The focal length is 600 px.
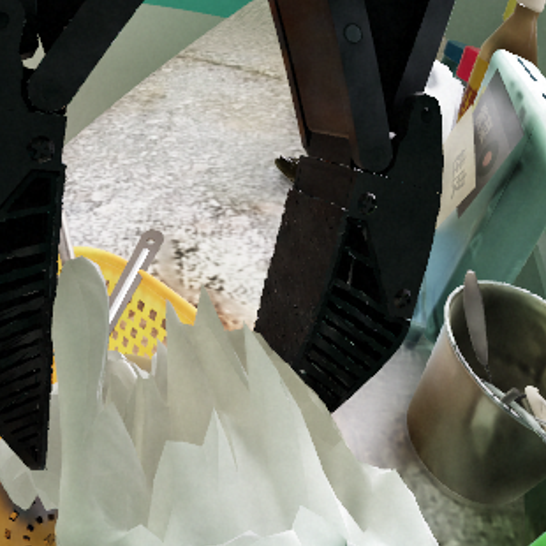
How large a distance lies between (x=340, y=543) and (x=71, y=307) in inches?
2.42

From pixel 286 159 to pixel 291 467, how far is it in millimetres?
654

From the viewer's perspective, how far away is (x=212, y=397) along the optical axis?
0.389 ft

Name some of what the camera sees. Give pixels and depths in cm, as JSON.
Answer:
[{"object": "crumpled pale wad", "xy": [182, 501], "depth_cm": 8.8}]

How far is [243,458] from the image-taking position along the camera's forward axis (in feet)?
0.335

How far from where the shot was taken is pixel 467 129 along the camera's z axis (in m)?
0.538

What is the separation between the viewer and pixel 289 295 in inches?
5.43

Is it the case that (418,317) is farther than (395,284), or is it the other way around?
(418,317)

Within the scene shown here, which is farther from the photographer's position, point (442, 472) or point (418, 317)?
point (418, 317)

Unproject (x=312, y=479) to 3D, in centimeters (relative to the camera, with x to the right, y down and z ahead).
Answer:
(0.8, 3.7, 10.4)

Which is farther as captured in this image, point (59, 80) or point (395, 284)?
point (395, 284)

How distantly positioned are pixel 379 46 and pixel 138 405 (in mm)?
93

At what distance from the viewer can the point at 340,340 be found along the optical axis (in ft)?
0.435

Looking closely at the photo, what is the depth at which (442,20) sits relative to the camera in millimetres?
125

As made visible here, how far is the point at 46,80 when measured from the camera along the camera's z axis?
0.093 meters

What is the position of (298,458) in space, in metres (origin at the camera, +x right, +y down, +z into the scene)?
(0.005, 0.033, 0.104)

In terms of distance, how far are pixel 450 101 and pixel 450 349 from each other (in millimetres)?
295

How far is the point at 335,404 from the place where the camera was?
0.140 metres
